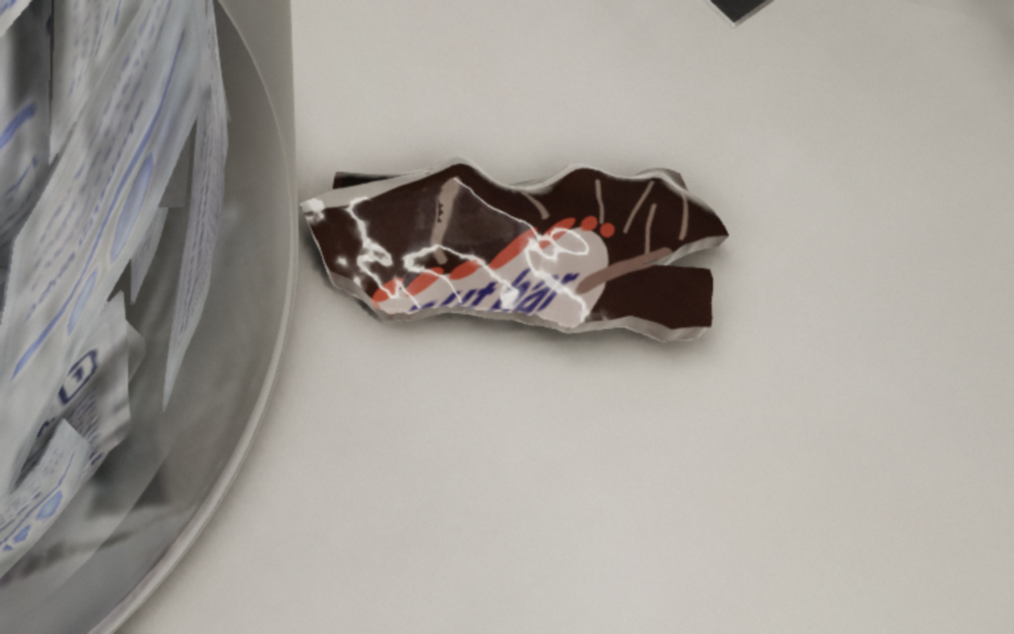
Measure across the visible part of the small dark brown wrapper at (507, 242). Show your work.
Actual span ~ 7.5 cm
Edges: (310, 228), (681, 256)
Apparent span = sqrt((681 - 310)**2 + (256 - 228)**2) = 372 px
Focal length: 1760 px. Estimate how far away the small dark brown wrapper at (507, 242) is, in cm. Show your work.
Depth = focal length * actual span / apparent span = 1760 * 7.5 / 372 = 35.5 cm
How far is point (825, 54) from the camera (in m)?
0.397
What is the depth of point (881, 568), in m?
0.344
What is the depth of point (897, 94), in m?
0.394
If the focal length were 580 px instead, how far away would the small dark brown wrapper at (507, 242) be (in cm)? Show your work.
Depth = focal length * actual span / apparent span = 580 * 7.5 / 372 = 11.7 cm
